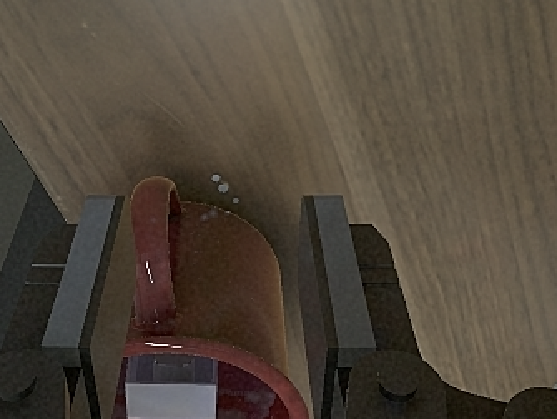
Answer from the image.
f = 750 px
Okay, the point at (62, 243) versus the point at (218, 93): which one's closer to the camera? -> the point at (62, 243)
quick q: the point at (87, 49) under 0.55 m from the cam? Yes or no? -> yes
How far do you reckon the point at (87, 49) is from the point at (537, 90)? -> 0.159 m
